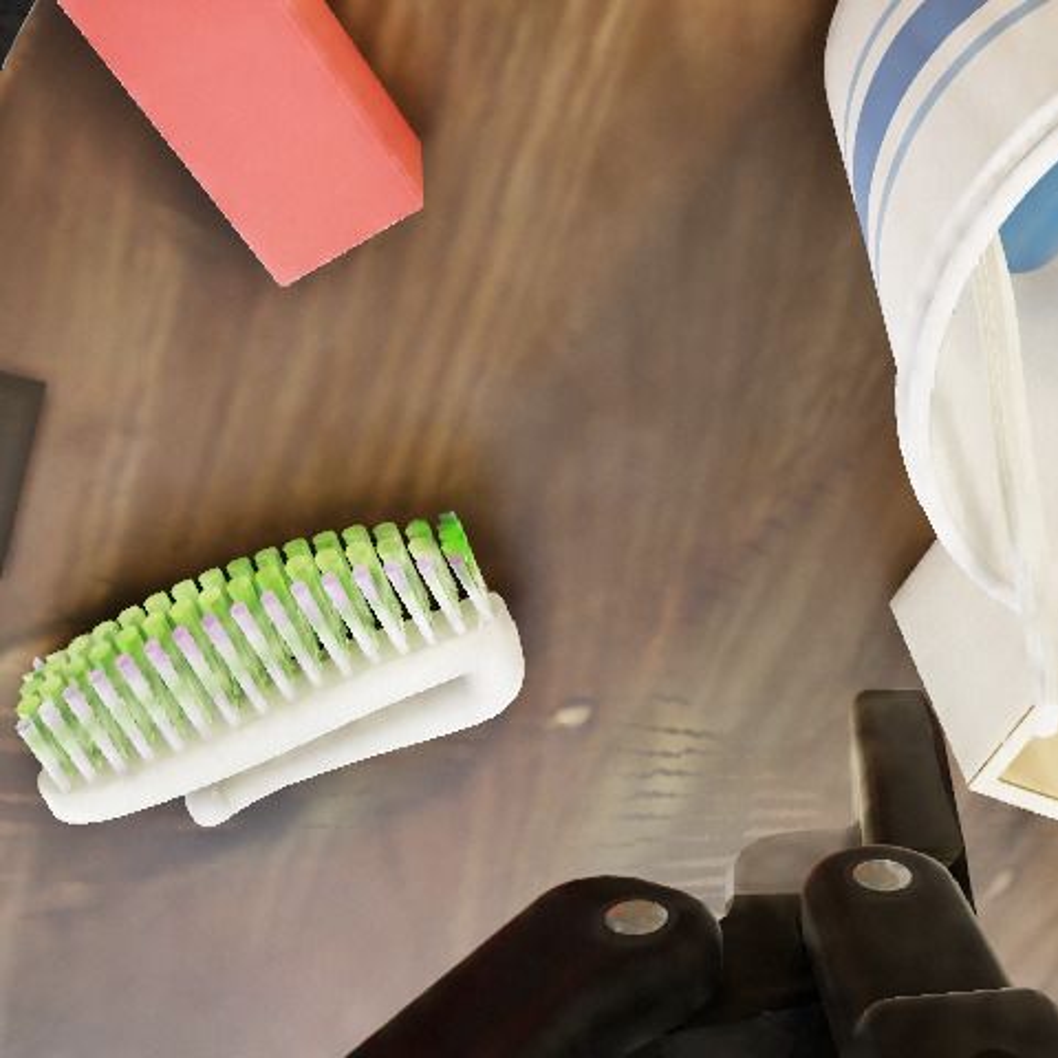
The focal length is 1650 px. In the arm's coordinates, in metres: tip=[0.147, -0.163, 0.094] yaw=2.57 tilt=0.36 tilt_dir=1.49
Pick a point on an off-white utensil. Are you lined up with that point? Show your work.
Off-white utensil: at (1015, 501)
Spot straight below the gripper: (745, 149)
Error right in the picture ≈ 0.015 m
Error up in the picture ≈ -0.003 m
Picture right, in the arm's axes = (cos(yaw), sin(yaw)) = (cos(2.57), sin(2.57)) = (-0.841, 0.541)
Picture up, in the arm's axes = (-sin(yaw), cos(yaw)) = (-0.541, -0.841)
Move = error right × picture right + error up × picture up = 0.015 × (-0.841, 0.541) + (-0.003) × (-0.541, -0.841) = (-0.011, 0.011) m
Goal = tip + move = (0.147, -0.163) + (-0.011, 0.011) = (0.136, -0.152) m
Length of the move = √((-0.011)² + 0.011²) = 0.016 m
Lined up (within 0.02 m)? 0.016 < 0.02, so yes
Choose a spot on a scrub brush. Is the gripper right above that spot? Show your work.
Scrub brush: at (175, 708)
Spot straight below the gripper: (745, 149)
Error right in the picture ≈ -0.122 m
Error up in the picture ≈ -0.111 m
Picture right, in the arm's axes = (cos(yaw), sin(yaw)) = (cos(2.57), sin(2.57)) = (-0.841, 0.541)
Picture up, in the arm's axes = (-sin(yaw), cos(yaw)) = (-0.541, -0.841)
Move = error right × picture right + error up × picture up = -0.122 × (-0.841, 0.541) + (-0.111) × (-0.541, -0.841) = (0.163, 0.027) m
Goal = tip + move = (0.147, -0.163) + (0.163, 0.027) = (0.310, -0.136) m
Length of the move = √(0.163² + 0.027²) = 0.165 m
Lined up (within 0.02 m)? 0.165 ≥ 0.02, so no
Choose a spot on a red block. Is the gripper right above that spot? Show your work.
Red block: at (347, 155)
Spot straight below the gripper: (745, 149)
Error right in the picture ≈ -0.070 m
Error up in the picture ≈ 0.015 m
Picture right, in the arm's axes = (cos(yaw), sin(yaw)) = (cos(2.57), sin(2.57)) = (-0.841, 0.541)
Picture up, in the arm's axes = (-sin(yaw), cos(yaw)) = (-0.541, -0.841)
Move = error right × picture right + error up × picture up = -0.070 × (-0.841, 0.541) + 0.015 × (-0.541, -0.841) = (0.051, -0.050) m
Goal = tip + move = (0.147, -0.163) + (0.051, -0.050) = (0.198, -0.213) m
Length of the move = √(0.051² + (-0.050)²) = 0.071 m
Lined up (within 0.02 m)? 0.071 ≥ 0.02, so no
